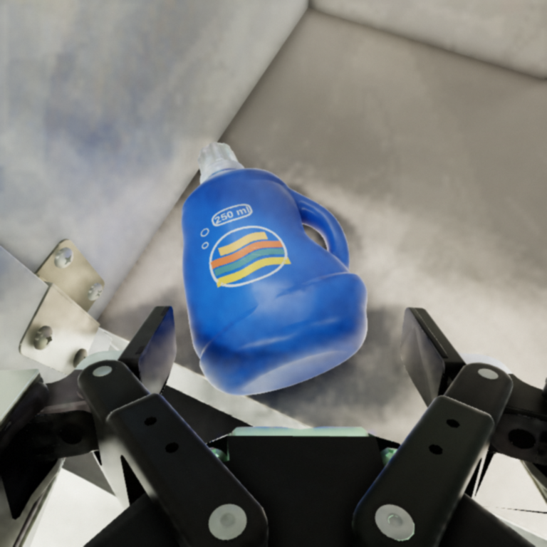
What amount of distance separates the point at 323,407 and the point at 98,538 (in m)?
0.120

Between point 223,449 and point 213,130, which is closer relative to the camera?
point 223,449

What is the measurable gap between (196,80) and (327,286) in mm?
120

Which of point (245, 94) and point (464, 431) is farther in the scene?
point (245, 94)

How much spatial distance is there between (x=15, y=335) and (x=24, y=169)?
1.97 inches

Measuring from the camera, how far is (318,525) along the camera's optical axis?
0.213 feet

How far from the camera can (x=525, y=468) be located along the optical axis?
4.27 inches

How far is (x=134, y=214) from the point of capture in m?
0.181

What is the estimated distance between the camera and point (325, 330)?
0.451 ft

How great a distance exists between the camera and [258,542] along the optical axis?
57mm

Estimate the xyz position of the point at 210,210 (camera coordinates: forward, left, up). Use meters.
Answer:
(0.167, 0.027, 0.027)

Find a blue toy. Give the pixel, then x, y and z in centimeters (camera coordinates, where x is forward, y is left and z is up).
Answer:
[251,224], at (16.0, 0.9, 2.0)

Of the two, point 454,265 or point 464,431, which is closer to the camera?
point 464,431

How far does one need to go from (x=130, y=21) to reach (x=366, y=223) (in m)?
0.143

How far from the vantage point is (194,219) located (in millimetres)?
170

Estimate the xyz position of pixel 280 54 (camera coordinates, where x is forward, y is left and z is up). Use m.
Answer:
(0.276, -0.005, 0.155)

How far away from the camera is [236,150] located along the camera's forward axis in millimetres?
235

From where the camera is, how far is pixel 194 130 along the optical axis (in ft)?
0.669
